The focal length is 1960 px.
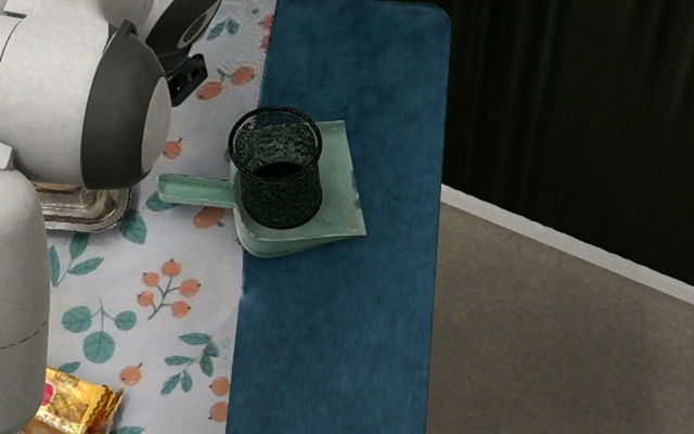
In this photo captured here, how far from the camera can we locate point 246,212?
79.47 inches

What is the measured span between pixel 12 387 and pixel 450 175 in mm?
1523

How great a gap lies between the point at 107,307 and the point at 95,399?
0.424ft

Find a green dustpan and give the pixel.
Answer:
[181, 189]

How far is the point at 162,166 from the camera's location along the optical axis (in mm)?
2053

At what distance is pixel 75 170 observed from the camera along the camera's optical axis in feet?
4.35

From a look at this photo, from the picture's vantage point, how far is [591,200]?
269.3cm

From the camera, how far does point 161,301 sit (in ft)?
6.44

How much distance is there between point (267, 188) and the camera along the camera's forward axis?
1949 millimetres

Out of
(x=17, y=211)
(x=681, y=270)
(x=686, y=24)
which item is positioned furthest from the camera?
(x=681, y=270)

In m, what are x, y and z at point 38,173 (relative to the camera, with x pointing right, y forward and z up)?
(-0.209, 1.331, 0.030)

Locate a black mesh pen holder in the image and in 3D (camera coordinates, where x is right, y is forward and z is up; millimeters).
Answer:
(286, 201), at (-60, 1968, 16)

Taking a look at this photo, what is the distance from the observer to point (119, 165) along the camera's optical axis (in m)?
1.32

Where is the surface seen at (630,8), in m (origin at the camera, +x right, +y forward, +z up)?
(0.340, 2.350, 0.250)

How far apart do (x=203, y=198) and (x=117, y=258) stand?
10.6cm

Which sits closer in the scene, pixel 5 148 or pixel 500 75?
pixel 5 148

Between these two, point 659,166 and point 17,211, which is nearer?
point 17,211

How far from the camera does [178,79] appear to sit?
1969mm

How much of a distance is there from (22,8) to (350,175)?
0.73 metres
